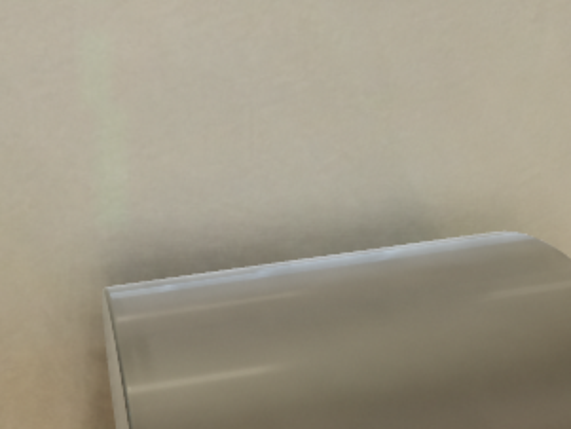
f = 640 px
Input: Estimate how far from the lens point (416,31) is.
Output: Approximately 10.5cm.
Input: what is distance between the grey cylinder near (441,399) and point (545,122)
Output: Straight line: 6.0cm.
Input: What's the distance to the grey cylinder near (441,399) from the camera position?
Output: Roughly 7.8cm.
